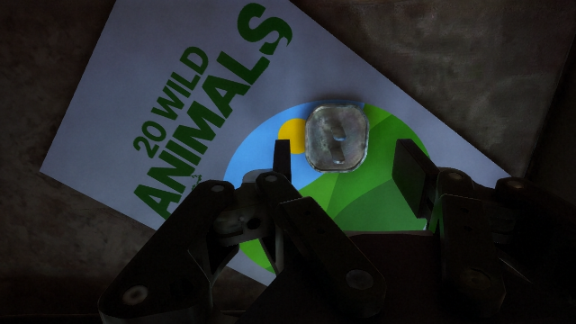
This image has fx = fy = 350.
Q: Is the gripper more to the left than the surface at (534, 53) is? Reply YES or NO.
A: YES
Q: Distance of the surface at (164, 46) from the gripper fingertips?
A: about 10.1 centimetres
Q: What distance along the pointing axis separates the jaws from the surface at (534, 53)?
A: about 2.4 centimetres
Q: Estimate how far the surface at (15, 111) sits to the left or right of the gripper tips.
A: left 17.2 centimetres
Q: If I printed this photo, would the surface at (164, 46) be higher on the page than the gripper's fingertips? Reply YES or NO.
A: YES
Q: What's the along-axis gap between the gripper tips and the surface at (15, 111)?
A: about 2.5 centimetres
